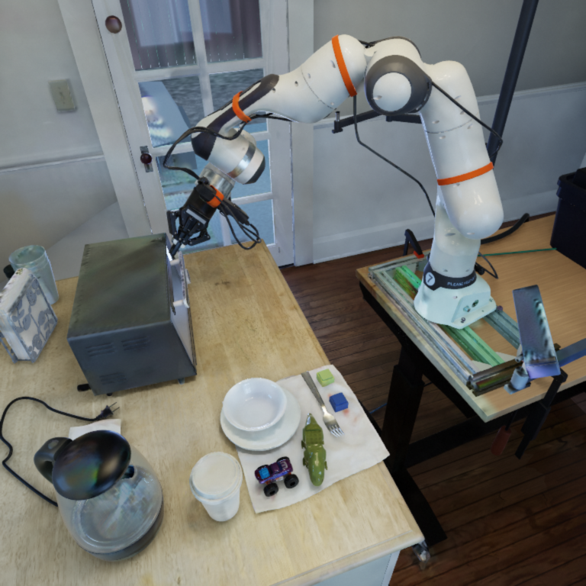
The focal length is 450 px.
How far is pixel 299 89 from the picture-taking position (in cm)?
90.7

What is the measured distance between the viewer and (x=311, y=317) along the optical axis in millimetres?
2577

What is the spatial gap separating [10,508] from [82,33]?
179.2cm

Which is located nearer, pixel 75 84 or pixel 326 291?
pixel 75 84

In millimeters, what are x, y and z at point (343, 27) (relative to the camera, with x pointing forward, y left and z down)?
(2170, -242, -1267)

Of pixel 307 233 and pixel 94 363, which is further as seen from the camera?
pixel 307 233

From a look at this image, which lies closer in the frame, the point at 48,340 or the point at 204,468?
the point at 204,468

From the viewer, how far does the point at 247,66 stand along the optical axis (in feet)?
7.010

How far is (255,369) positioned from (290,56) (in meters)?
1.679

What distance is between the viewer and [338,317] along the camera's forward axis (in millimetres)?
2568

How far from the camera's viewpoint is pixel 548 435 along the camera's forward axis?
1.965 meters

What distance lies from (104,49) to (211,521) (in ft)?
6.300

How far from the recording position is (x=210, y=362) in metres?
1.123

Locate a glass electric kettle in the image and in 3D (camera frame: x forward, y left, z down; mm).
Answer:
(105, 514), at (685, 282, 334)

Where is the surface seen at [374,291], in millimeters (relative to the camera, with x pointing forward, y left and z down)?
(1399, -250, -6)

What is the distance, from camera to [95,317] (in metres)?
0.955

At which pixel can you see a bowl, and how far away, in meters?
(254, 405), 1.006 meters

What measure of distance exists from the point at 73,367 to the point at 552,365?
103.1 centimetres

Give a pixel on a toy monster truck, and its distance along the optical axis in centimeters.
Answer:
[281,472], 84.9 centimeters

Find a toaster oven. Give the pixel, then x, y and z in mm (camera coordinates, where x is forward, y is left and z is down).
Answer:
[122, 278], at (1053, 395, -33)

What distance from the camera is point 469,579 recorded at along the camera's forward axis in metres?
1.546
